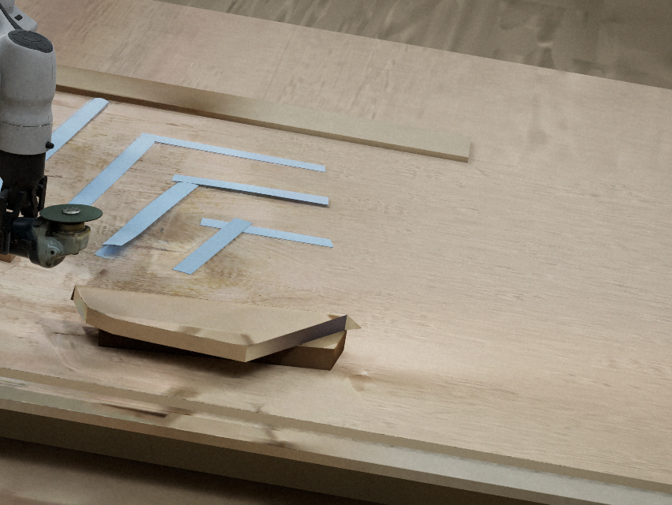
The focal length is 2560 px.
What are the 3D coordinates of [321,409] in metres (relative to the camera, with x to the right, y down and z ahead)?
(-0.023, 0.244, 3.989)

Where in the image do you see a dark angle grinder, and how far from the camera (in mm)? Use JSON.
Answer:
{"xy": [45, 245], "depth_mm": 3965}

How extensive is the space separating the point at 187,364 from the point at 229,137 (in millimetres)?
1066

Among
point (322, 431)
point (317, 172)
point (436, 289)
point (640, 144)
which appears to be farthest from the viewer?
point (640, 144)

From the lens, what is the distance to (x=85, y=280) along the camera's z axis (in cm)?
430.8

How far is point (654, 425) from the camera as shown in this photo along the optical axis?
13.506 ft

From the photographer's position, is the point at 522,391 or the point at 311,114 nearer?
the point at 522,391

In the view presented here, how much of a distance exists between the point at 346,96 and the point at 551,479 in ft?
5.40

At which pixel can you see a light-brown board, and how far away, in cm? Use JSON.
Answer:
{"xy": [233, 336], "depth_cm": 402.7}

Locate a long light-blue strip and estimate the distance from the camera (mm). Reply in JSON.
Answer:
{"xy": [171, 200], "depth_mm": 4688}

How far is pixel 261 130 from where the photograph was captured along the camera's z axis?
511.9cm

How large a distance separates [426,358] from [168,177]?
2.654 feet

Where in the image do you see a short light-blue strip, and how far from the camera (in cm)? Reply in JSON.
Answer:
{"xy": [204, 256], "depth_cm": 447.1}

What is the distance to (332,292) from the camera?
4.42 m

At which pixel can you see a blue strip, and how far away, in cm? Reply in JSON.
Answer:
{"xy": [303, 196], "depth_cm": 479.6}

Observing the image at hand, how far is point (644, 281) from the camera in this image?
15.369 ft

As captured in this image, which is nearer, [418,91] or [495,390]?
[495,390]

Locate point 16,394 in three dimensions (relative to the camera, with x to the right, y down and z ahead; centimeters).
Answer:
(-48.7, 21.6, 391.6)

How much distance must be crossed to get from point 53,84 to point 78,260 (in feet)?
1.74

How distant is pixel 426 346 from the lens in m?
4.27

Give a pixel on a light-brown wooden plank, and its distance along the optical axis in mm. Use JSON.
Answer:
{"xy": [310, 127], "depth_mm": 5140}

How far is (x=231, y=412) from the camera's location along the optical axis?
12.960 ft

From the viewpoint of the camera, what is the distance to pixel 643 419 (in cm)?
413.3
